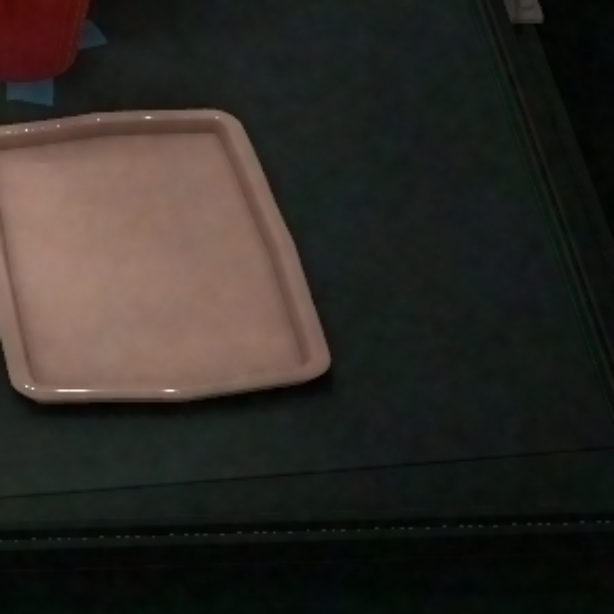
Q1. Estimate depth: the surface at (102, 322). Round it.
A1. 5 feet

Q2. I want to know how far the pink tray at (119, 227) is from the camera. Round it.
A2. 6 feet

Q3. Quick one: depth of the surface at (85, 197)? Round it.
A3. 6 feet

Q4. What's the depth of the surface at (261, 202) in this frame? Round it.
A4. 6 feet

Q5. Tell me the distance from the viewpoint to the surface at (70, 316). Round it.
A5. 5 feet

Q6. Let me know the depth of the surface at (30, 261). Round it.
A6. 5 feet

